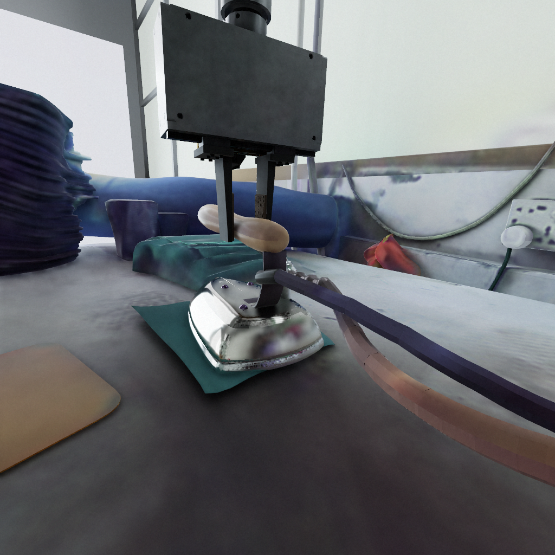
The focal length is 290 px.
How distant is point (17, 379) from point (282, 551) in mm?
240

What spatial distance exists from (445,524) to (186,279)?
0.43 meters

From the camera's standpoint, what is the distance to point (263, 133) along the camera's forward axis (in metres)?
0.26

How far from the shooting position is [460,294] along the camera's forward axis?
503 mm

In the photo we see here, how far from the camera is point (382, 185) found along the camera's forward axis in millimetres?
783

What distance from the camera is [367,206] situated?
83.1cm

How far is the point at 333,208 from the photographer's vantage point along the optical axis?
0.88m

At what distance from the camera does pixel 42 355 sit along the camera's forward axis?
0.27m

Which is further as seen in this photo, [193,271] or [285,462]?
[193,271]

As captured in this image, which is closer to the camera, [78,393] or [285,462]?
[285,462]

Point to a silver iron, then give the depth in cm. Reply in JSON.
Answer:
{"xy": [223, 309], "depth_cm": 27.1}

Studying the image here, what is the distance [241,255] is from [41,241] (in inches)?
14.66

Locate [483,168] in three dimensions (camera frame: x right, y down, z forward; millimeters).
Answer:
(441, -233, 620)

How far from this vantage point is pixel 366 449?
18.1 cm

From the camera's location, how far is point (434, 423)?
0.10 metres

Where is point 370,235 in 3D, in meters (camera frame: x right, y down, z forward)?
(0.268, -0.121, 0.835)

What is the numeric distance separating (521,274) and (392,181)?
37.0 centimetres

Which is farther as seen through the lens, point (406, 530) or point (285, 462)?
point (285, 462)
